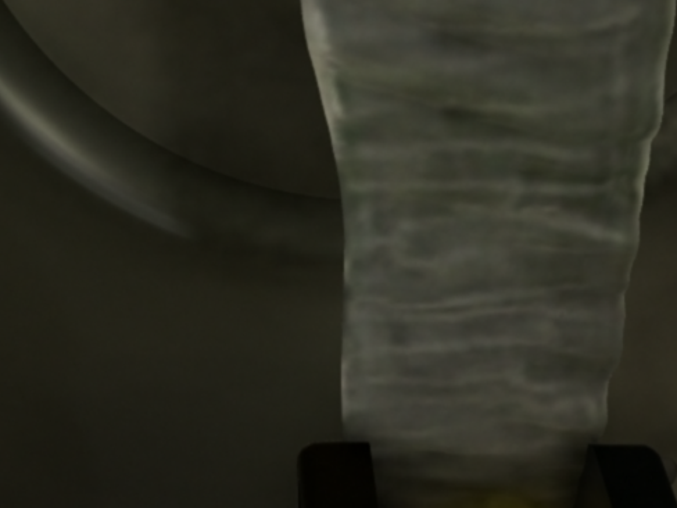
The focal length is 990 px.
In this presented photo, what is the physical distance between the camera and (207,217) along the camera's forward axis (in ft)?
0.645

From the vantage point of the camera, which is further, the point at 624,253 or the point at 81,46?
the point at 81,46

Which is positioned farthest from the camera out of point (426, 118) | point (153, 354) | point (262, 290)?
point (262, 290)

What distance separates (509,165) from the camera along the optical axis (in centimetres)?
8.4

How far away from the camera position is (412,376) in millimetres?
95

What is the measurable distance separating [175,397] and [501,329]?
0.087 meters

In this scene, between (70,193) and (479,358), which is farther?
(70,193)

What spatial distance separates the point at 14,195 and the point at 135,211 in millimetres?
26

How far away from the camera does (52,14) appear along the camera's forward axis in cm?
17.1

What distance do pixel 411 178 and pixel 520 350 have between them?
2.2 cm

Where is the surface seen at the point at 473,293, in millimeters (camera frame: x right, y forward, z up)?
(12, 90, -4)

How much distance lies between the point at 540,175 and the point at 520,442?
1.18 inches

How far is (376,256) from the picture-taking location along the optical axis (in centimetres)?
8.8

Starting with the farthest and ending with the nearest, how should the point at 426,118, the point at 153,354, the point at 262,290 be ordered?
the point at 262,290 → the point at 153,354 → the point at 426,118

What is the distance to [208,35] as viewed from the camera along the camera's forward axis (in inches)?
6.86

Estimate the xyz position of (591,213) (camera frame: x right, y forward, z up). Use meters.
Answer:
(0.022, 0.087, 0.003)

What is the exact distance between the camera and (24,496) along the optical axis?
0.140 m

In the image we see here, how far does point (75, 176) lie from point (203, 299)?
33 mm

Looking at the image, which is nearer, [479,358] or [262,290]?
[479,358]

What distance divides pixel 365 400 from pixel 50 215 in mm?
98

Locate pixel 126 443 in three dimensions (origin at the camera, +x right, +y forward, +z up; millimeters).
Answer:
(-34, 156, -30)

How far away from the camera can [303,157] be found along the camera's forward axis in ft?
0.633

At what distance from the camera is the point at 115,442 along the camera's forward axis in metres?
0.155
